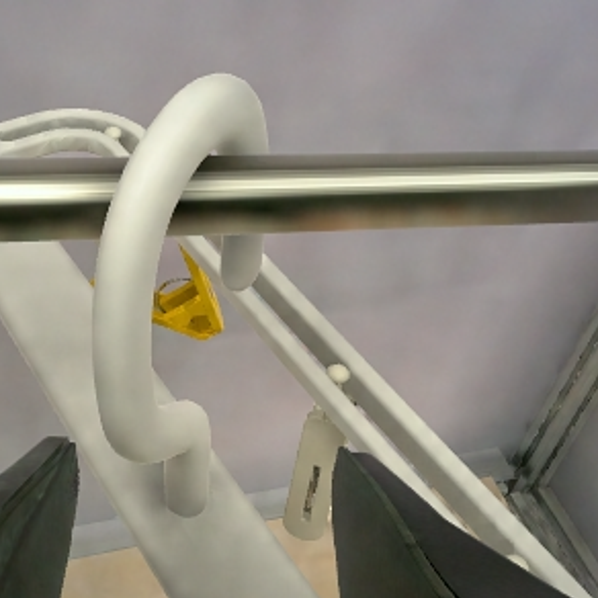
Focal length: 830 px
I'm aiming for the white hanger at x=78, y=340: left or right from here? Hmm, left.
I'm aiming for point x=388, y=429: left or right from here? Hmm, right.
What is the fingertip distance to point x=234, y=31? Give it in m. Roughly 0.347 m.
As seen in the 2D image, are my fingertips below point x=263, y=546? No.
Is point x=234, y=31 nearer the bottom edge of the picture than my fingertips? No.
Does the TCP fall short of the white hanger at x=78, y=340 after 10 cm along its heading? no
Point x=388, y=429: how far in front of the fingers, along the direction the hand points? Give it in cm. Close to 4.2 cm.
